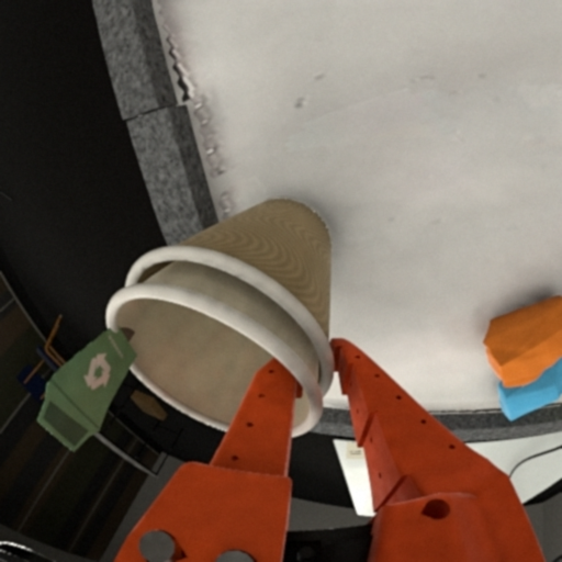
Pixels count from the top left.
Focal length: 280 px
What is the distance between the orange crumpled paper @ 539,328 and the beige paper cup @ 289,229, measured point to point?
147 millimetres.

For this photo, is the point at 436,397 or the point at 300,41 closer to the camera?
The point at 300,41.

I want to know how far the beige paper cup @ 289,229 is from the camera.
108 millimetres.

Looking at this photo, is the orange crumpled paper @ 539,328 farther from the camera than the point at 485,495? (yes/no)
Yes.

How far away from the viewer does the point at 423,220 sit?
132 millimetres.

How far off is the point at 190,524 from whoever took this picture?
26 millimetres.

Which is closer to the camera if you compare the point at 315,115 and the point at 422,375?
The point at 315,115.

Please give distance of the point at 436,397 from the point at 190,524.
245 millimetres.

